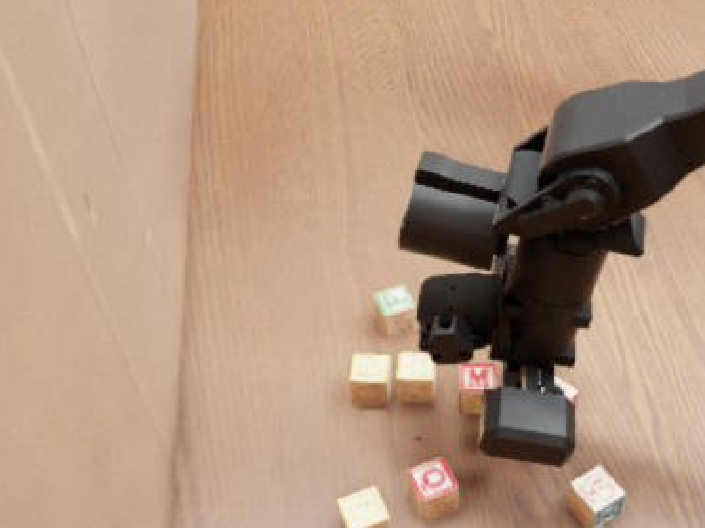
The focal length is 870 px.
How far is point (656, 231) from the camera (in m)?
0.88
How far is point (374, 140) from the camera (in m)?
0.98
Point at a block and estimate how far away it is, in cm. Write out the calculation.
Position in the image: (370, 527)
Edges: (343, 527), (386, 511)
Size in the image = sqrt((386 - 343)^2 + (527 - 511)^2) = 46 px
Actual size ≈ 3.2 cm
Distance from the camera = focal length * actual size / size in the image = 870 * 3.2 / 46 = 60.5 cm
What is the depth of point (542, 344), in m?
0.59
